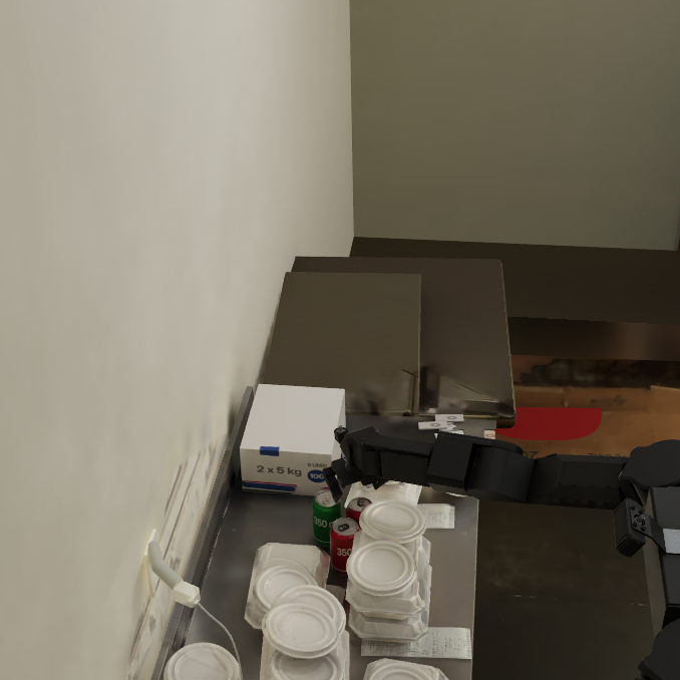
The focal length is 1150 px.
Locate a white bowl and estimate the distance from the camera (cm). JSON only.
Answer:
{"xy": [203, 670], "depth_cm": 208.0}

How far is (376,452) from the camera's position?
229.4 cm

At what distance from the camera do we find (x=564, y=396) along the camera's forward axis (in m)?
4.306

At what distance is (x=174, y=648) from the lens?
229.4cm

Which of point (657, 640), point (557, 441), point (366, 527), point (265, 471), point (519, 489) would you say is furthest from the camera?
point (557, 441)

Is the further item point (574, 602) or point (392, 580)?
point (574, 602)

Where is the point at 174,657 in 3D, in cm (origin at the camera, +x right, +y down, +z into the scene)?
(-30.2, 57.7, 208.9)

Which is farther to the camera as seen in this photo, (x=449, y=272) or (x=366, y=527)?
(x=449, y=272)

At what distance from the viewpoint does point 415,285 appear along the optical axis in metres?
3.418

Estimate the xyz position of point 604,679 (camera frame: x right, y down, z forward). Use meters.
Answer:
(0.746, 0.959, 3.249)

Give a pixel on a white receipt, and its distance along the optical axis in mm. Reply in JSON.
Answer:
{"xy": [457, 637], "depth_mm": 2350}

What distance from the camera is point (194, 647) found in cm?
211.3

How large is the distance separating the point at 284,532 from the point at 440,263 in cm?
128.8

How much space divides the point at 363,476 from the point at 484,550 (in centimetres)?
137.5

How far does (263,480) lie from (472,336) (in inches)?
34.48

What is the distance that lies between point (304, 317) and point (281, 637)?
56.42 inches

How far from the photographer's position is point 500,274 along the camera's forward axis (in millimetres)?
3555

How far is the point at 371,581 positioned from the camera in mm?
2234

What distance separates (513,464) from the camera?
218.9 cm
